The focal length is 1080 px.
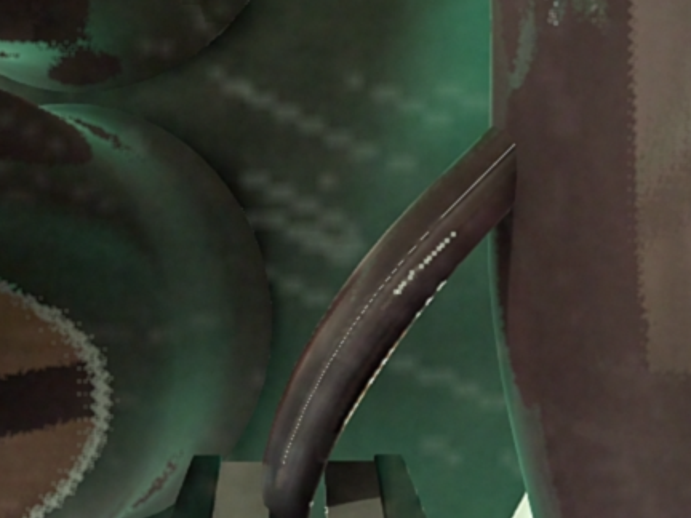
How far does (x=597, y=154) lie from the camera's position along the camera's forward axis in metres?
0.120

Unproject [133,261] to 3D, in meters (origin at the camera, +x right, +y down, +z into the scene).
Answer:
(-0.045, 0.001, 0.225)

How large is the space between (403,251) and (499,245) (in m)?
0.015

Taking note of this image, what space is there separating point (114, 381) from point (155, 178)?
0.081m

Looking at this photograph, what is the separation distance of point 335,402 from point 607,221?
0.043 meters

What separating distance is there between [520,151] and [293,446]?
0.159 feet

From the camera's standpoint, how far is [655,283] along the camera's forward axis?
0.116 metres

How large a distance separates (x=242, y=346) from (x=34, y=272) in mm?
112

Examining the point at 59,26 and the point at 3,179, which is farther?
the point at 59,26

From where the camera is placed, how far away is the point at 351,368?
0.140 meters

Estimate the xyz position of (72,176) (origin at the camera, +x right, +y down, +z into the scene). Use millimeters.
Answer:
(-56, -17, 219)

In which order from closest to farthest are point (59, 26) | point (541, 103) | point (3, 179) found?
point (541, 103) → point (3, 179) → point (59, 26)

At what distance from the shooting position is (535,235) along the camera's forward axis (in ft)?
0.437

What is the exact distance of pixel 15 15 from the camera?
23.7cm

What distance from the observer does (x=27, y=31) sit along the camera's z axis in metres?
0.253

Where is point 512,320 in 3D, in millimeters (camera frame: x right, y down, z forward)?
(22, 8, 143)

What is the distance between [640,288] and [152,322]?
0.132 m

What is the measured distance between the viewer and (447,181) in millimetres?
144

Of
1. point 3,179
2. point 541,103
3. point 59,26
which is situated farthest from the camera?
point 59,26

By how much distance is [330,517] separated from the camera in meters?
0.143

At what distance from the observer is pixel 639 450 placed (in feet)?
0.402

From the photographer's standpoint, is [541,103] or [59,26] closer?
[541,103]
